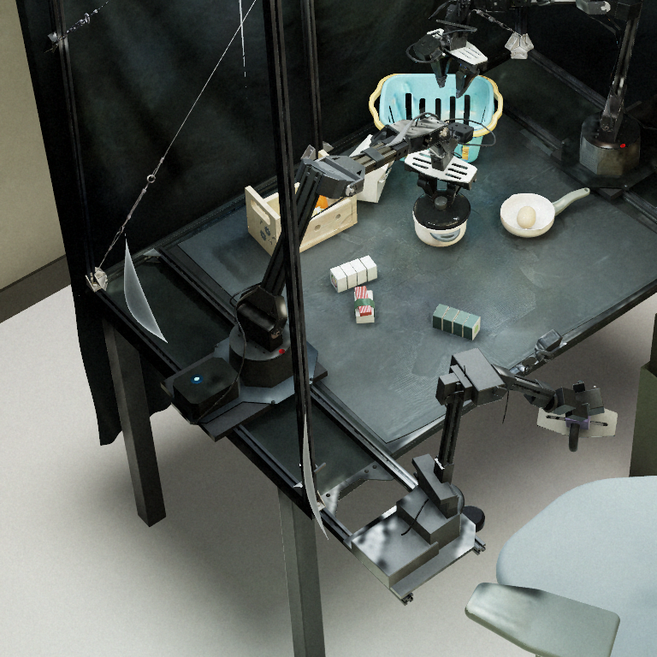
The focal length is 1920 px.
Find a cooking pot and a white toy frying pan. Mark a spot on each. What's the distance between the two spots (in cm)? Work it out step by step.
Cooking pot: at (440, 235), depth ≈ 396.3 cm
White toy frying pan: at (542, 206), depth ≈ 406.2 cm
Offset across the image ≈ 23.1 cm
Depth offset = 406.2 − 396.3 = 9.9 cm
Distance = √(offset across the image² + depth offset²) = √(23.1² + 9.9²) = 25.1 cm
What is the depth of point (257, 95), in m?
3.983
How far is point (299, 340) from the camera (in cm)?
321.3
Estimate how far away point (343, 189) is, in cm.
359.3
